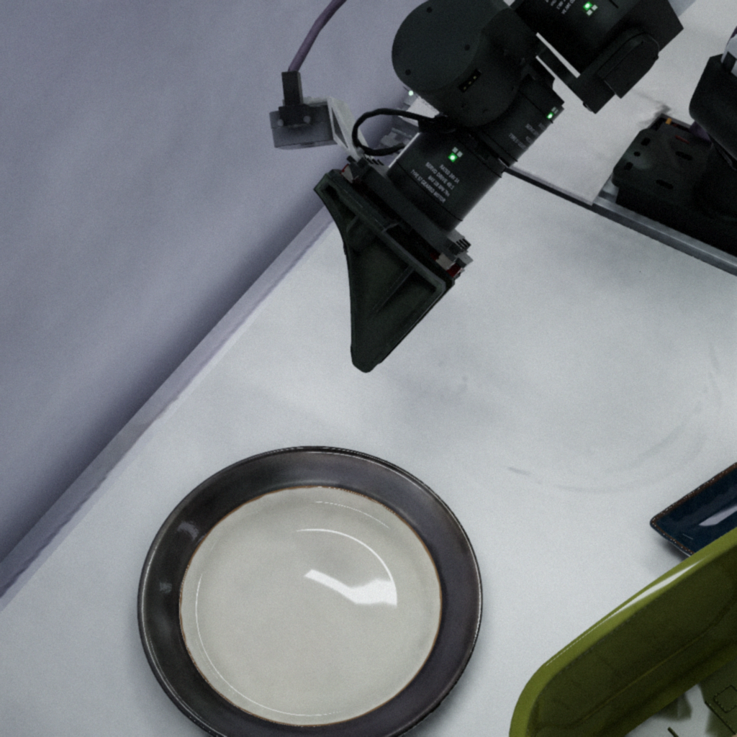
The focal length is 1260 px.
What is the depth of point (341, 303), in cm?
102.2
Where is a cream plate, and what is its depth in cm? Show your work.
Location: (290, 547)
Opposite edges: (137, 591), (482, 591)
Size in pixels = 482 - 137 = 345 px
Physical size ≈ 22.9 cm
Distance from the camera = focal length × physical size / size in pixels = 1260 × 22.9 / 345 = 83.6 cm
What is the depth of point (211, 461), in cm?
93.2
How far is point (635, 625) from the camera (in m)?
0.696
